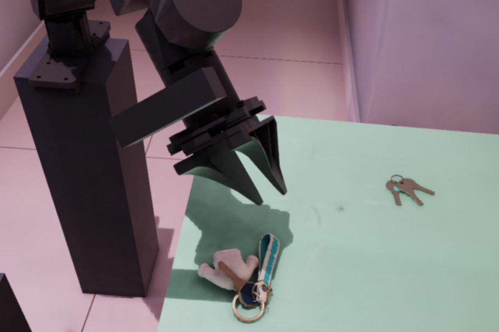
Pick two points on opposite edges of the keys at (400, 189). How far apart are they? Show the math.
Actual size ≈ 4.9 cm
Endpoints: (386, 182), (421, 201)
Size in pixels = √((421 - 386)² + (201 - 182)²) = 40 px
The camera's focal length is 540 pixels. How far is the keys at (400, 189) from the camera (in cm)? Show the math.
Depth = focal length · actual size / size in pixels = 540 · 4.9 / 40 = 66.2 cm
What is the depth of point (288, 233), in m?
0.597
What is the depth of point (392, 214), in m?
0.630
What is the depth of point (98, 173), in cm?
93.6
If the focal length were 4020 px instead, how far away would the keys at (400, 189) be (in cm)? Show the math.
Depth = focal length · actual size / size in pixels = 4020 · 4.9 / 40 = 492.4 cm
